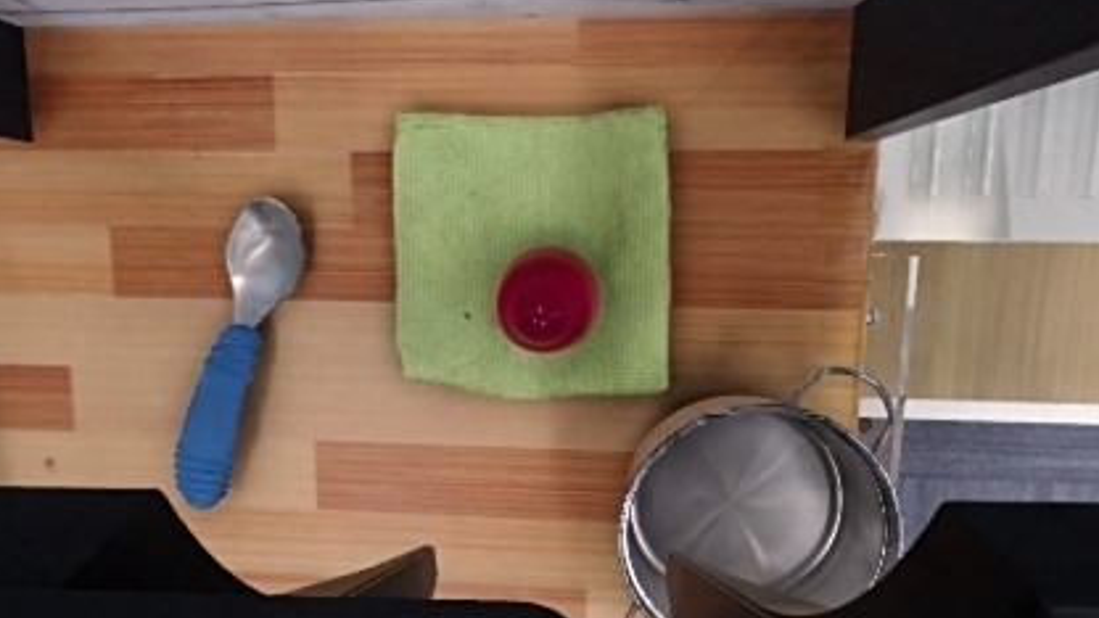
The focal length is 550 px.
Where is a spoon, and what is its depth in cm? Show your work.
Pixel: (273, 257)
Endpoints: (203, 509), (278, 201)
Size in pixels = √((278 − 203)² + (509 − 201)²) = 317 px
True size ≈ 13.2 cm
Distance = focal length × true size / size in pixels = 550 × 13.2 / 317 = 22.9 cm
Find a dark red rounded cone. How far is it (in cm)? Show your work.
Pixel: (545, 281)
Endpoints: (548, 242), (548, 353)
Size in pixels = 353 − 242 = 111 px
True size ≈ 3.9 cm
Distance = focal length × true size / size in pixels = 550 × 3.9 / 111 = 19.3 cm
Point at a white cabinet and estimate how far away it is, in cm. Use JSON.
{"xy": [999, 413], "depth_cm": 32.8}
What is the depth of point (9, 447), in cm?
24.7
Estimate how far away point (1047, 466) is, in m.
0.80
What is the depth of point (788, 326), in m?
0.22
